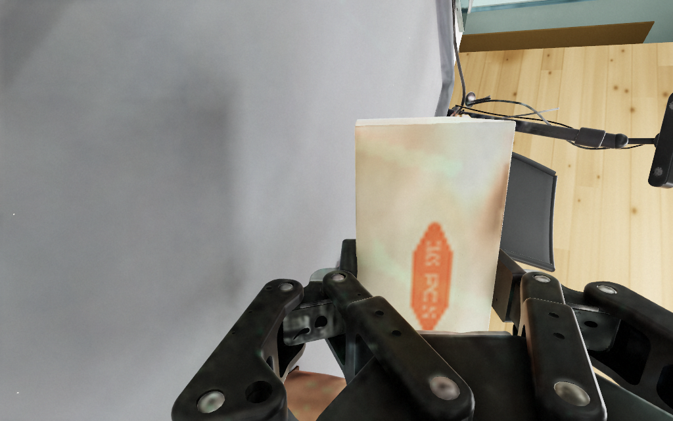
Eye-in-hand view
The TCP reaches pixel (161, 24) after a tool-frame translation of twelve centimetres to the left, eleven centimetres up and one centimetre forward.
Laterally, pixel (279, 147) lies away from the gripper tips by eight centimetres to the left.
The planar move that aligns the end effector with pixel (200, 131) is eleven centimetres to the left and six centimetres up.
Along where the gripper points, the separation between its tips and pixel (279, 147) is nine centimetres.
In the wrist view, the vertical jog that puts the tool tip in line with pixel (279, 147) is four centimetres up.
